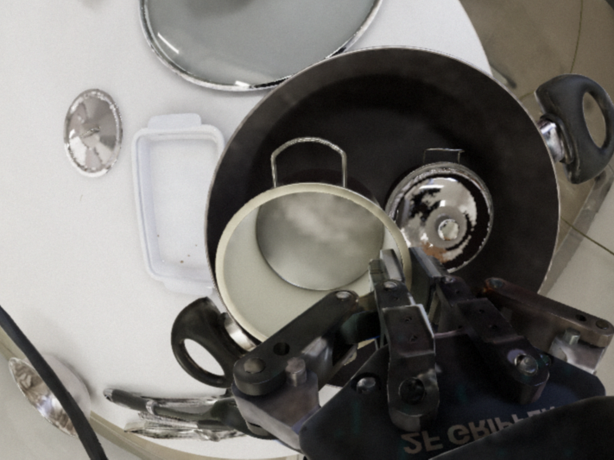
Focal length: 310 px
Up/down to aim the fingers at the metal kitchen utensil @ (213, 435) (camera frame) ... Down.
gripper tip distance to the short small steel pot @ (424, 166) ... 10.4 cm.
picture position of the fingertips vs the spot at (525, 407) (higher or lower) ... Higher.
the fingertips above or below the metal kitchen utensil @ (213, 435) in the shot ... Above.
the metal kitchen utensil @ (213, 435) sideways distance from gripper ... Left by 21.6 cm.
